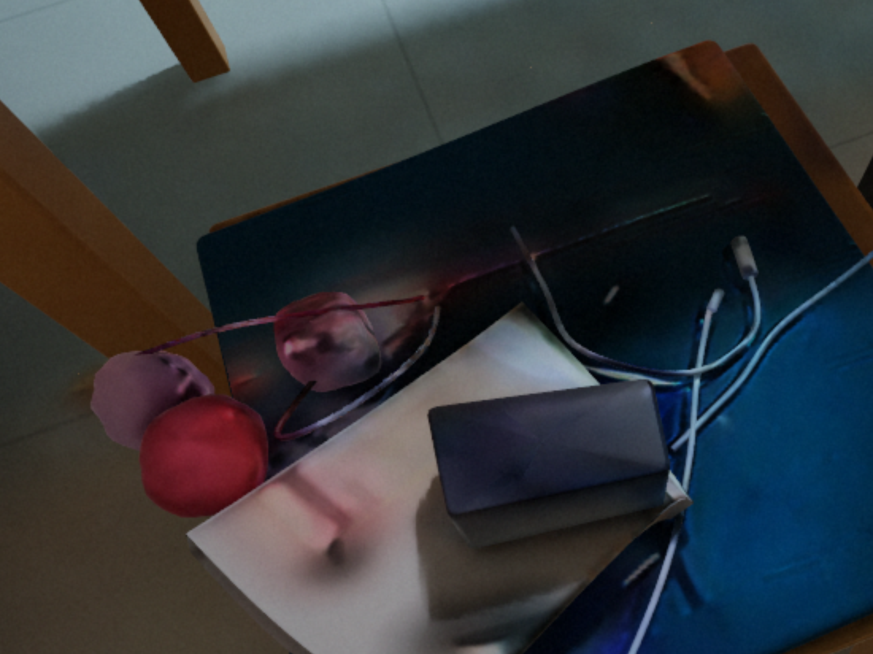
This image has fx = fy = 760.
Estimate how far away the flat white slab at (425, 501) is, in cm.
39.9
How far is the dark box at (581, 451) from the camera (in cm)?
33.9
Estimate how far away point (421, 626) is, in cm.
36.6
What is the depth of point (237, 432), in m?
0.397
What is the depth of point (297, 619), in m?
0.374
